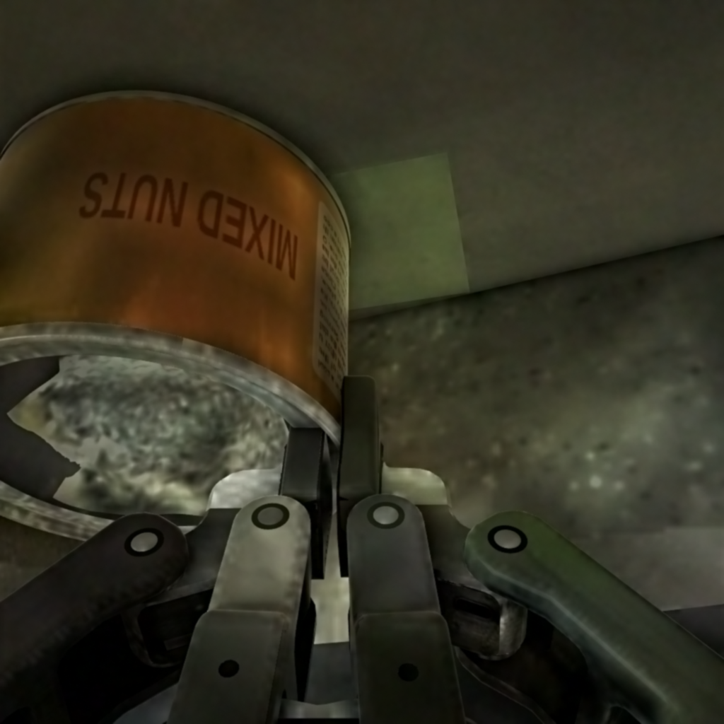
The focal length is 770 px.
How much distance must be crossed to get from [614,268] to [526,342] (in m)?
0.031

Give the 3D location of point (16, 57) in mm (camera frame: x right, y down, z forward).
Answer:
(-72, -63, 159)

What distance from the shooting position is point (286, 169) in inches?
6.18

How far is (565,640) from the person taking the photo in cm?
11.7

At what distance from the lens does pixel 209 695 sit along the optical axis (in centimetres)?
8.8

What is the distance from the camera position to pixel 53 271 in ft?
0.414

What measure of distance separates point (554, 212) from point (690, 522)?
3.19 inches

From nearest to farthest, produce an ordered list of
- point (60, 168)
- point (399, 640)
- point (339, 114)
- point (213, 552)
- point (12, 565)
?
point (399, 640) → point (213, 552) → point (60, 168) → point (339, 114) → point (12, 565)

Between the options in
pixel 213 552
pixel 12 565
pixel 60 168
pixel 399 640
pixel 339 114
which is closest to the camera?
pixel 399 640

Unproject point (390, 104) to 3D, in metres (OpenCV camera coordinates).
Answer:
(0.006, -0.056, 0.167)

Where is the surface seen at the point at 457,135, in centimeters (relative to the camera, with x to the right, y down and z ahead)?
(2.2, -5.2, 17.4)

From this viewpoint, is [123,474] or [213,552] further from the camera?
[123,474]

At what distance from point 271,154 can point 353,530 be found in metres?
0.080

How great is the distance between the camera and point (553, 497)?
0.182 metres

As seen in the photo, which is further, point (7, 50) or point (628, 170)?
point (628, 170)

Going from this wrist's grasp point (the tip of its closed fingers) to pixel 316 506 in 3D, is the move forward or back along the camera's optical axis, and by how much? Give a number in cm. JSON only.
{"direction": "back", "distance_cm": 3.6}

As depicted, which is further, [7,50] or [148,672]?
[7,50]

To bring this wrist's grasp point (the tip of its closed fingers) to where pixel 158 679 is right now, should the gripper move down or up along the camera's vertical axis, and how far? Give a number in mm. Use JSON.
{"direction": "down", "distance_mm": 38}

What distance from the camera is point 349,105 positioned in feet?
0.551

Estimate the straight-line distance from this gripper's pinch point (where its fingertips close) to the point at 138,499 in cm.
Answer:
6.1

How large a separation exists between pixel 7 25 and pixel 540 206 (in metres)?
0.125

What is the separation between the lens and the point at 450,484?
19.3 centimetres

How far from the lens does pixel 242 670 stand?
9.1 centimetres

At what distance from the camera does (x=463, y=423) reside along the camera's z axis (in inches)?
7.89

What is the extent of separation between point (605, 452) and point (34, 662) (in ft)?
0.433

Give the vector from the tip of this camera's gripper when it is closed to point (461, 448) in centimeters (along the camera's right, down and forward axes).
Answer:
(3.1, 1.1, 3.4)

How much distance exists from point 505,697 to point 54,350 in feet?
0.383
